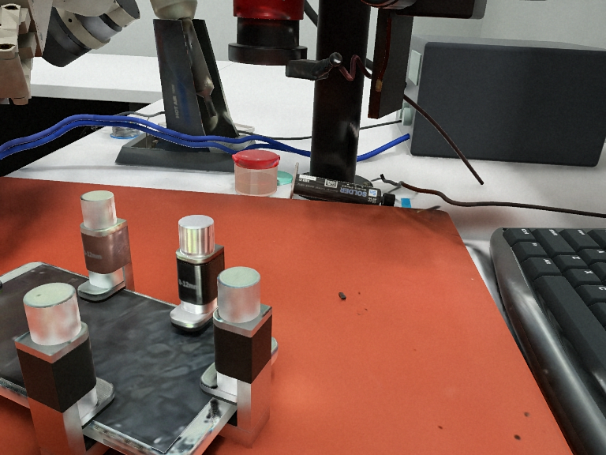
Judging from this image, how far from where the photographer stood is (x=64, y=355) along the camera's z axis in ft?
0.504

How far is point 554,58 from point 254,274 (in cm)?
51.6

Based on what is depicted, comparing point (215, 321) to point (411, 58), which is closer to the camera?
point (215, 321)

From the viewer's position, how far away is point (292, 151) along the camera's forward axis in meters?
0.524

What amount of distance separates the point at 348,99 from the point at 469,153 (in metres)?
0.232

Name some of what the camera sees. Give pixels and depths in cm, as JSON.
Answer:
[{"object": "dark cable", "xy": [475, 174], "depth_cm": 49.7}, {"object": "black solder paste syringe", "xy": [366, 197], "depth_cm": 42.6}]

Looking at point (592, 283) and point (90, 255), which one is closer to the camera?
point (90, 255)

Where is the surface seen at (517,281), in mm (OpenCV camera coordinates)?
(132, 33, 304)

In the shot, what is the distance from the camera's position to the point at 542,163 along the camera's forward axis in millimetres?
592

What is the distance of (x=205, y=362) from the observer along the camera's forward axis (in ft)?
0.666

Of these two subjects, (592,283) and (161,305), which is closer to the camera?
(161,305)

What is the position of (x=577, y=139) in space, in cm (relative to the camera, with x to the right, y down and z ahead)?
(32.3, -10.3, 57.6)

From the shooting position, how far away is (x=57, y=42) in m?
0.659

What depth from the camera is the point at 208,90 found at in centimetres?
50.4

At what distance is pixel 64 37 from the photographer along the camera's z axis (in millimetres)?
656

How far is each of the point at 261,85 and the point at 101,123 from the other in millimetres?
642

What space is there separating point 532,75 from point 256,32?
1.121 ft

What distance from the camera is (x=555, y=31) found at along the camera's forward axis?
0.915 meters
